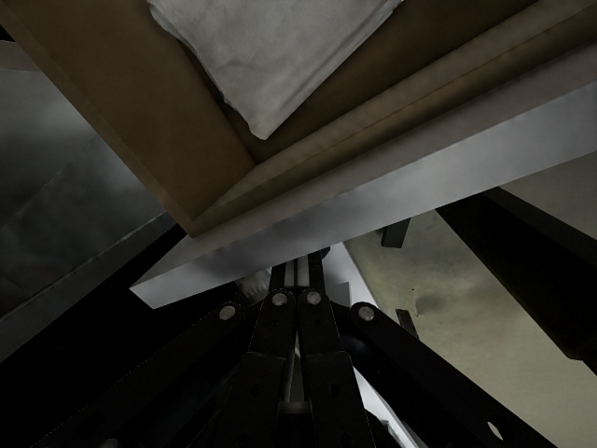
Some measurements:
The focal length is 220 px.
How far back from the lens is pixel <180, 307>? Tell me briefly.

Close to 7.6 inches.

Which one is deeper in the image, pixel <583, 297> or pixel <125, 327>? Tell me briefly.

Looks like pixel <583, 297>.

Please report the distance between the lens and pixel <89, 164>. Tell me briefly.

I'd say 11.6 inches.

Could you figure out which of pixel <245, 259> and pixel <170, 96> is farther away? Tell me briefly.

Pixel <170, 96> is more distant.

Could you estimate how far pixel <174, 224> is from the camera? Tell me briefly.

Approximately 8.7 inches.

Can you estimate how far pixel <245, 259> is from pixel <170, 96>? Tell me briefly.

approx 5.7 inches

